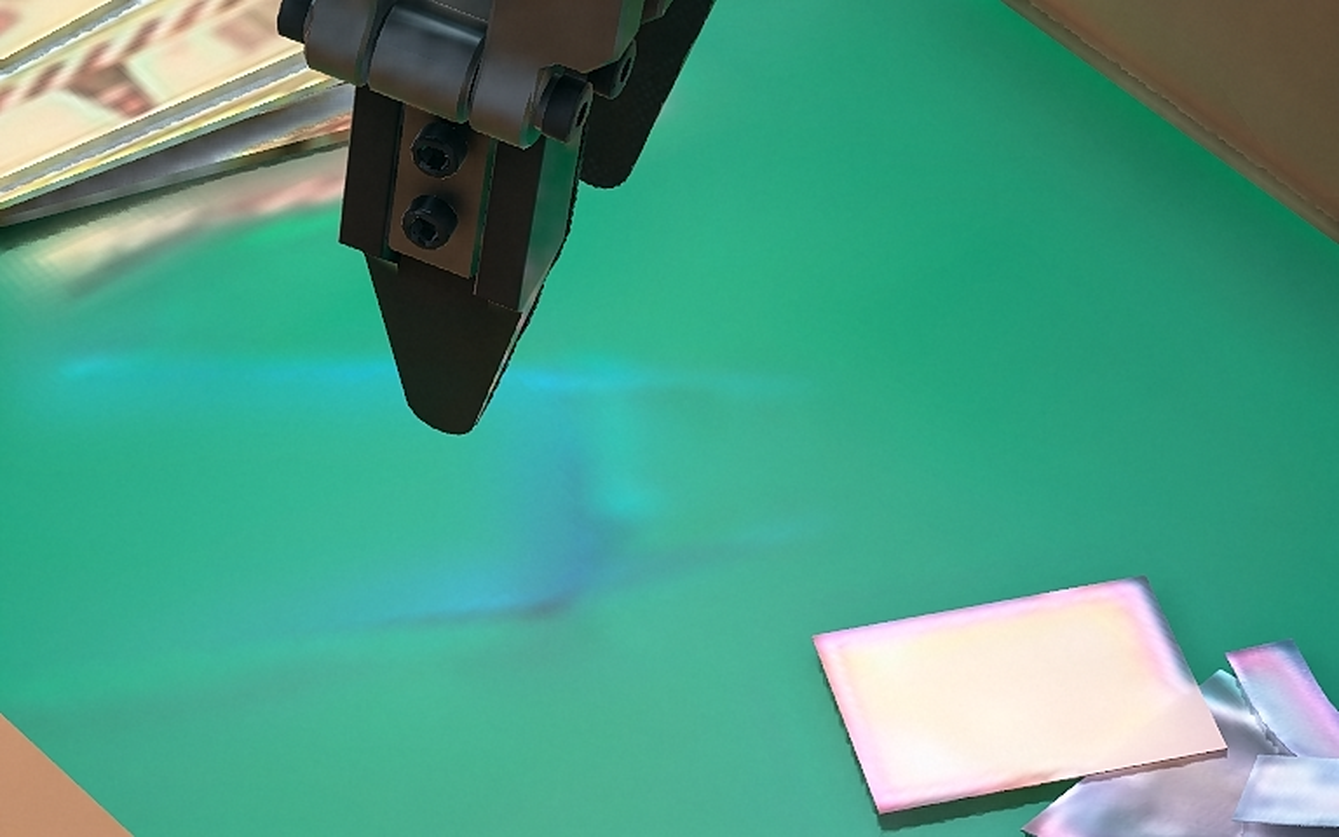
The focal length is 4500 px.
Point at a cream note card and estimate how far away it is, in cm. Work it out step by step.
Position in the image: (1008, 666)
Opposite edges: (845, 725), (1187, 660)
Apparent span = sqrt((1187 - 845)^2 + (725 - 660)^2) = 348 px
Real span: about 5.4 cm
Depth = focal length * real span / apparent span = 4500 * 5.4 / 348 = 69.8 cm
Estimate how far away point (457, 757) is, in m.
0.685
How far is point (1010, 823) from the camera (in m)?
0.671
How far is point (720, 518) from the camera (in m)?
0.725
